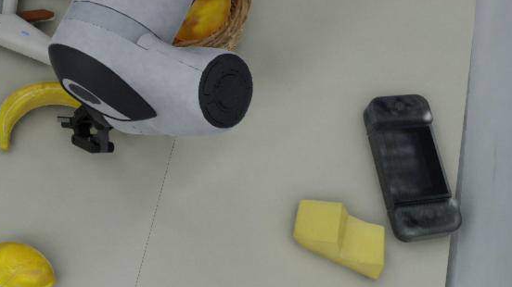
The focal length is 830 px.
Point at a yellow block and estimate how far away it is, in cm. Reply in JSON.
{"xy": [331, 221], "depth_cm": 104.3}
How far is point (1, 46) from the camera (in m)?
1.044
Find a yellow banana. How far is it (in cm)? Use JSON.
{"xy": [6, 116], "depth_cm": 98.2}
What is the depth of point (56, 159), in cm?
100.3
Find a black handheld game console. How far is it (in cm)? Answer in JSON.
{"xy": [403, 183], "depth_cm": 110.3}
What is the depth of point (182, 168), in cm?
105.0
